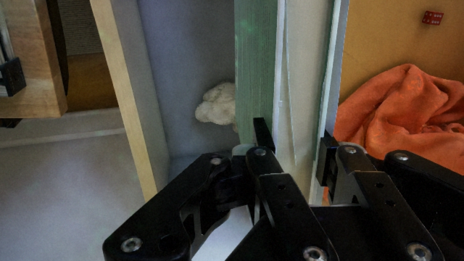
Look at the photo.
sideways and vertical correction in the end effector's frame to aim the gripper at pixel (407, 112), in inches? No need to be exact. 8 inches to the right, 3 inches down
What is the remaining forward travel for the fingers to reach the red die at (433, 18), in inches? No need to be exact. 9 inches
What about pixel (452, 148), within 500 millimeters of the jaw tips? yep
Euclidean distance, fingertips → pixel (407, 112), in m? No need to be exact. 0.31 meters
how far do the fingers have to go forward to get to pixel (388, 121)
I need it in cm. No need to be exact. 22 centimeters
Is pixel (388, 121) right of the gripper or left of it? right
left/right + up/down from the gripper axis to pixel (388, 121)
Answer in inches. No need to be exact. 8 inches to the right, 4 inches down
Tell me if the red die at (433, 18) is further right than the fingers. yep
